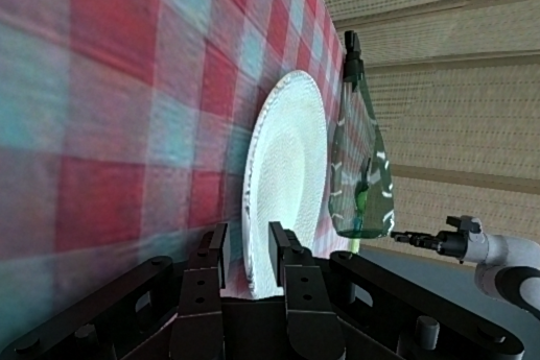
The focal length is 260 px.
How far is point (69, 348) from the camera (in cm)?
7.2
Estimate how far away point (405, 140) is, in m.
1.259
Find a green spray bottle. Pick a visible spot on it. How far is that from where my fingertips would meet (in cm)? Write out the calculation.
Where the fingertips would meet: pixel (249, 242), depth ~ 15.3 cm
Green spray bottle: pixel (355, 190), depth ~ 36.8 cm
Forward = object depth - fingertip depth = 36.8 - 15.3 = 21.5 cm
Right of the fingertips ~ 15.7 cm
Down from the fingertips ~ -4.2 cm
Total distance = sqrt(forward**2 + right**2 + down**2) = sqrt(21.5**2 + 15.7**2 + (-4.2)**2) = 27.0 cm
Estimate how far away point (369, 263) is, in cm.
10.1
